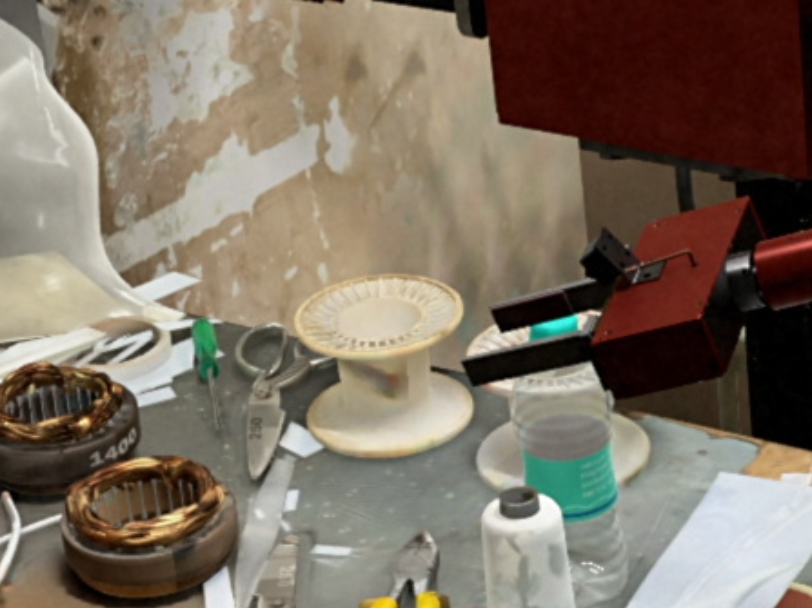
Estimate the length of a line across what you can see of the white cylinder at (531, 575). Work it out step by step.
Physical size ≈ 6.0 cm
Endpoints: (485, 579), (570, 572)
Size in the image = √((570 − 485)² + (579 − 572)²) = 85 px
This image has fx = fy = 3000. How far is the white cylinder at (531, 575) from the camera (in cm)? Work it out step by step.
Distance from the camera = focal length × physical size ÷ size in the image = 3000 × 6.0 ÷ 85 = 211.8 cm
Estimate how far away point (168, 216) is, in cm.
285.9
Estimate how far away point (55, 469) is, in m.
2.390
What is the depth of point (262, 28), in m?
2.915
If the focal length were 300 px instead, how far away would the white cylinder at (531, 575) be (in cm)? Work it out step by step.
Distance from the camera = focal length × physical size ÷ size in the image = 300 × 6.0 ÷ 85 = 21.2 cm
